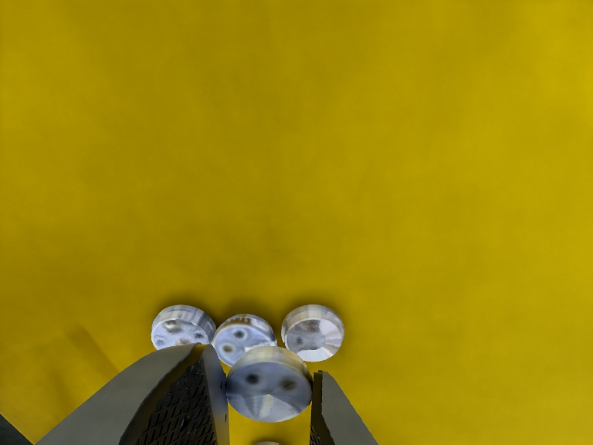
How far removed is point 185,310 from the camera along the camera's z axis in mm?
108

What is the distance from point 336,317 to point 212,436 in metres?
0.06

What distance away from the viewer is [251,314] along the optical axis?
11.2 cm

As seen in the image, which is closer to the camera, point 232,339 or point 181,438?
point 181,438

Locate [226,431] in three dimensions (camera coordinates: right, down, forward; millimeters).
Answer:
(-20, 59, 77)

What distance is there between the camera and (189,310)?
0.11 metres

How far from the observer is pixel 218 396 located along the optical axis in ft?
0.23

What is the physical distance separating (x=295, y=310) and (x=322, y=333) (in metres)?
0.01

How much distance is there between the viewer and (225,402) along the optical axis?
0.08m

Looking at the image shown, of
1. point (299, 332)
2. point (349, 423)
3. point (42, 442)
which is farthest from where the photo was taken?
point (299, 332)

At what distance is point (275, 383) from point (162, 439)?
3.6cm

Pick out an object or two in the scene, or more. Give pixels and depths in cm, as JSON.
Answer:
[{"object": "silvery disc", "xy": [285, 379], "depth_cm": 7.7}]

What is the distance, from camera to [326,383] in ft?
0.23

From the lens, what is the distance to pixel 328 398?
66 mm

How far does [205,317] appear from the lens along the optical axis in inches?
4.32

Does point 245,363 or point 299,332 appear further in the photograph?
point 299,332

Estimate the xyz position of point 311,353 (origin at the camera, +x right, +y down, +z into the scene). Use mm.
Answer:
(6, 53, 111)

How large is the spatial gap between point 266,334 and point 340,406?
49 millimetres
